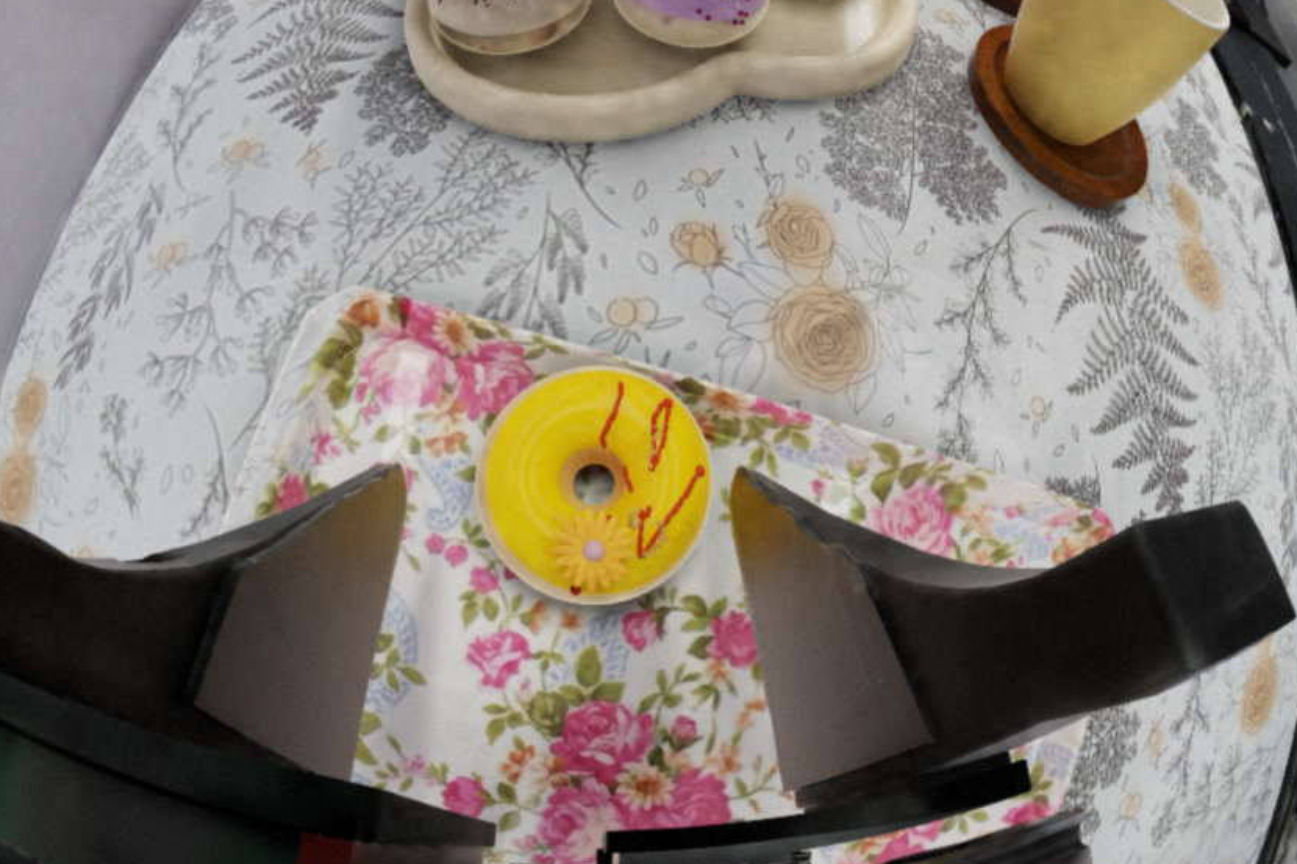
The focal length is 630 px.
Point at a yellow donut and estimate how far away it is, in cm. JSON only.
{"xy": [633, 446], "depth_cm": 16.8}
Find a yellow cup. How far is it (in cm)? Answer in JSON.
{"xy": [1080, 61], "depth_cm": 16.8}
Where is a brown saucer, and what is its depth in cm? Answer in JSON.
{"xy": [1094, 174], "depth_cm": 20.9}
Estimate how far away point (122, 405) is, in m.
0.22
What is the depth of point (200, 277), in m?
0.23
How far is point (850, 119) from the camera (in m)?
0.23
